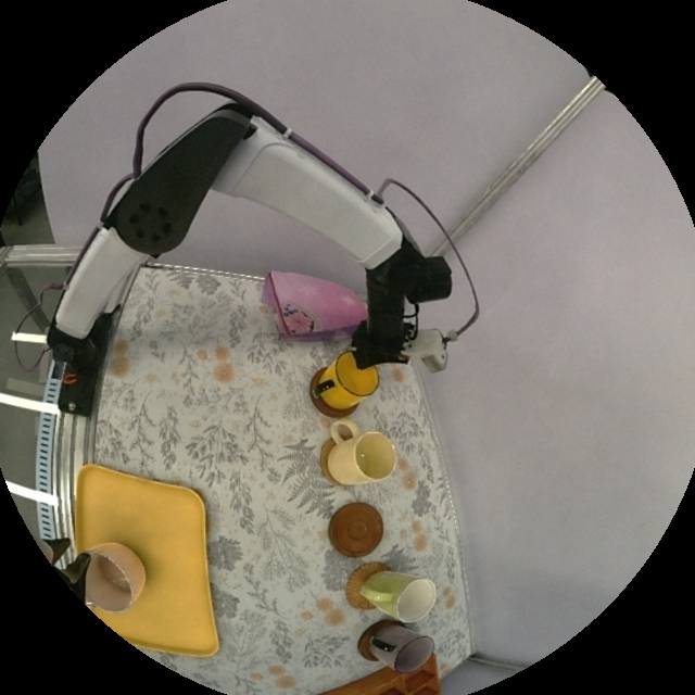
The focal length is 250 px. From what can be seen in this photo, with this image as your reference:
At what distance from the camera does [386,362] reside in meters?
0.423

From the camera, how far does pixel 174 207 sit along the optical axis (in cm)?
12.6

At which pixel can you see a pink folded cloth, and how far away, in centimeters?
[302, 299], 53.8 centimeters

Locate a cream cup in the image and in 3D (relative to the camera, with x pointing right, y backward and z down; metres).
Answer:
(351, 462), at (0.006, -0.352, 0.171)

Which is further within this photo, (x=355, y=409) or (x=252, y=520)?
(x=355, y=409)

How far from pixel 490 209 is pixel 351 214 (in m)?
0.519

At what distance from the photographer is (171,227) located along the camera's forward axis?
13.8cm

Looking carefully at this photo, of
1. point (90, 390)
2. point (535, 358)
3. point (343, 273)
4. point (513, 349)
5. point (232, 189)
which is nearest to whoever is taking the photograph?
point (232, 189)

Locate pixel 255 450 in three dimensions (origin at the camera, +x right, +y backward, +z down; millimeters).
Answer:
(-153, -380, 171)

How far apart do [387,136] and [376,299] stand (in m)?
0.336

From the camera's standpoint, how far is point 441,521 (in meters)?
0.461

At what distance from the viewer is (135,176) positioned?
0.107 metres

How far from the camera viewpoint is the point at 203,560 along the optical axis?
9.19 inches

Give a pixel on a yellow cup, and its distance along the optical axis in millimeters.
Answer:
(346, 393), 424 millimeters

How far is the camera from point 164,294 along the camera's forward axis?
1.391 ft

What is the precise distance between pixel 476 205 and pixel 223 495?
2.647ft

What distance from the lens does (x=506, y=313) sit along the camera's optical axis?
473mm

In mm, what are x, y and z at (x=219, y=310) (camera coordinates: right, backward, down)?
(-265, -477, -78)

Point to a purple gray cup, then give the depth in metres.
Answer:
(391, 630), 0.247 metres

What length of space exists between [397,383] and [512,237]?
0.451 metres

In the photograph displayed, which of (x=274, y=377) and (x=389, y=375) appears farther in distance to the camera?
(x=389, y=375)

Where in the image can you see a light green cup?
(415, 592)
